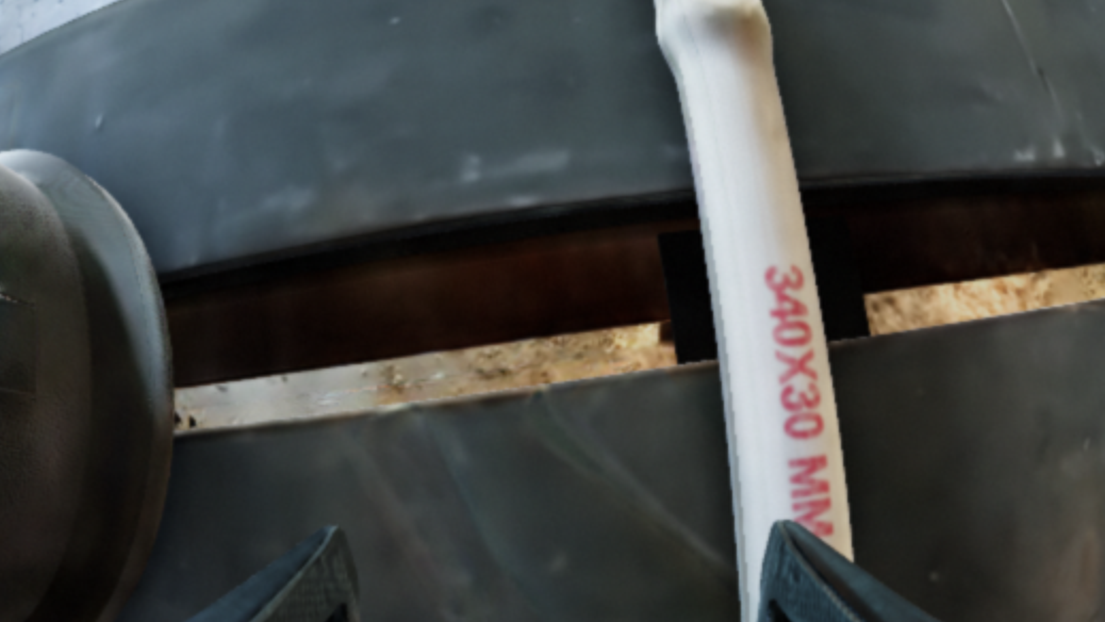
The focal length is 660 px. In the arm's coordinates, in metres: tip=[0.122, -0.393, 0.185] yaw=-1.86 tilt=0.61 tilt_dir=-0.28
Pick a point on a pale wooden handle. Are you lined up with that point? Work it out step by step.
Pale wooden handle: pixel (761, 188)
Going straight down, the gripper lands at: (560, 506)
Error right in the picture ≈ 0.059 m
Error up in the picture ≈ 0.089 m
Picture right, in the arm's axes = (cos(yaw), sin(yaw)) = (cos(-1.86), sin(-1.86)) = (-0.285, -0.958)
Picture up, in the arm's axes = (-sin(yaw), cos(yaw)) = (0.958, -0.285)
Move = error right × picture right + error up × picture up = 0.059 × (-0.285, -0.958) + 0.089 × (0.958, -0.285) = (0.068, -0.082) m
Goal = tip + move = (0.122, -0.393) + (0.068, -0.082) = (0.190, -0.475) m
Distance to move = √(0.068² + (-0.082)²) = 0.107 m
Lined up (within 0.02 m)? 0.107 ≥ 0.02, so no
